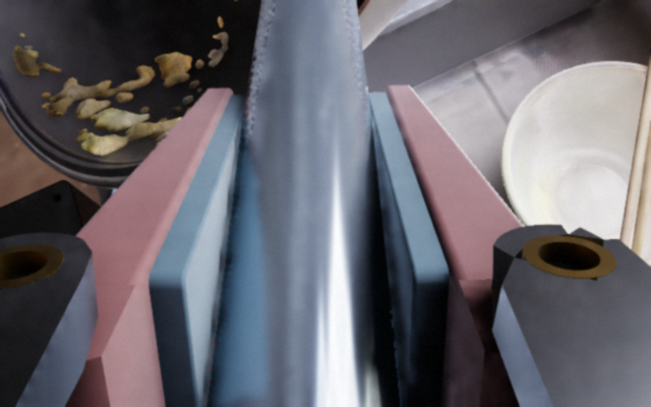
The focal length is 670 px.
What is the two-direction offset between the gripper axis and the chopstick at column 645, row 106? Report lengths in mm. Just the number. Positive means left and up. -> -185, -66
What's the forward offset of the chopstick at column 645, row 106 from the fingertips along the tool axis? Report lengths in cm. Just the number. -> 26
